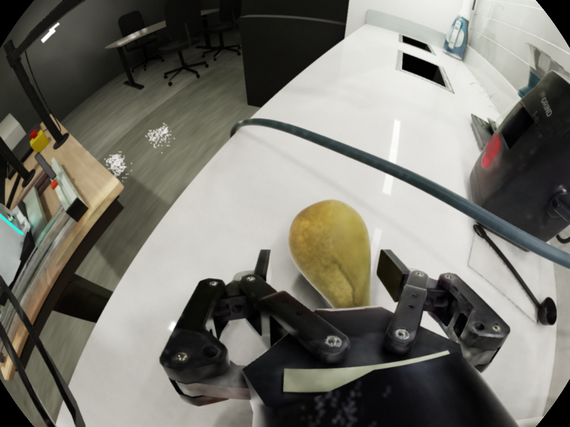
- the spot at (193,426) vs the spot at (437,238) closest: the spot at (193,426)
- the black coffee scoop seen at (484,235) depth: 21cm
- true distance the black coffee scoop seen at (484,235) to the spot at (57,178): 81cm
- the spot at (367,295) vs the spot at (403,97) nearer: the spot at (367,295)
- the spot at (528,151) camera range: 13cm
